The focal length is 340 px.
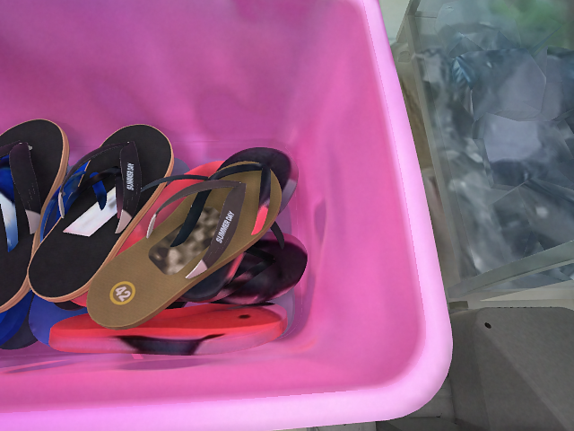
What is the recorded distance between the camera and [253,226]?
40.8cm

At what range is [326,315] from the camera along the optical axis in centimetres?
37.7

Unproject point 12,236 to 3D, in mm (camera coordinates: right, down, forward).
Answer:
(-319, 24, 391)

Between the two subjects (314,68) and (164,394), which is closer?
(164,394)

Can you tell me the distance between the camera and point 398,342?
9.10 inches

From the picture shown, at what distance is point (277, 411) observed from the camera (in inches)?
7.24

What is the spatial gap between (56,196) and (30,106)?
147 mm

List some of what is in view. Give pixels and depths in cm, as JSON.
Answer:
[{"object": "black flip flop", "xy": [47, 274], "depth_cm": 36.4}, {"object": "dark flip flop", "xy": [270, 155], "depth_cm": 48.4}]

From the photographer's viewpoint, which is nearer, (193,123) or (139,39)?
(139,39)

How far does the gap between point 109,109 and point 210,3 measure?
216 millimetres

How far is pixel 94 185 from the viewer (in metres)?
0.417

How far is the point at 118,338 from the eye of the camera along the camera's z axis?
0.338 m

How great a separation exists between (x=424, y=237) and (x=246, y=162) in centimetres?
28.1

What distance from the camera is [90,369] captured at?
0.274 m

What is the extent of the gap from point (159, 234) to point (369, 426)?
0.507 metres

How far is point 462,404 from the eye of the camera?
59.5 centimetres

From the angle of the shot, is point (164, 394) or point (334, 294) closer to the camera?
point (164, 394)

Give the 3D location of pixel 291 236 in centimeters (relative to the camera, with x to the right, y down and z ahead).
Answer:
(0.5, 2.8, 45.2)
